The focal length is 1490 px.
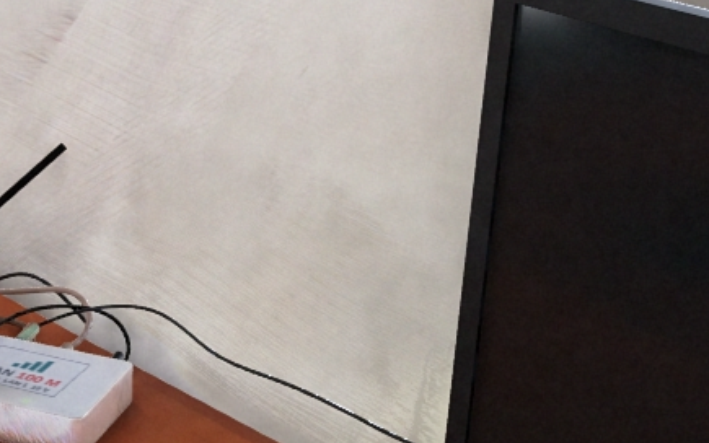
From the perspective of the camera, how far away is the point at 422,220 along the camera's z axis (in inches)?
33.76

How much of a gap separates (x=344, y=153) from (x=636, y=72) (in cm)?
30.5

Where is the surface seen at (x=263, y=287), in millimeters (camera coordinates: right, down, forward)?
(-59, 43, 967)

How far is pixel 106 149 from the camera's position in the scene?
106.0 cm

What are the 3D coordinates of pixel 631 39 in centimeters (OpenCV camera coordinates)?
(11.2, -7.4, 61.2)

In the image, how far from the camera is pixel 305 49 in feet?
2.952

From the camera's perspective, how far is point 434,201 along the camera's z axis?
0.849 metres

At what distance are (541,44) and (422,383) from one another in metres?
0.290

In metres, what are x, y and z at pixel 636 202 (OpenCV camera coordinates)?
(0.116, -0.008, 0.623)

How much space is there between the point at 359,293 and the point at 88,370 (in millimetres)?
196

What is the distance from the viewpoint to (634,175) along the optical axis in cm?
62.2

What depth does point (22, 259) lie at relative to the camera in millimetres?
1160

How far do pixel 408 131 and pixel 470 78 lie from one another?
0.057 m

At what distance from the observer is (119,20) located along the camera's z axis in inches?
40.26

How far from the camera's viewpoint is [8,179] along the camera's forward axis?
115.2 centimetres

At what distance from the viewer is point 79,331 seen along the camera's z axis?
3.690 ft
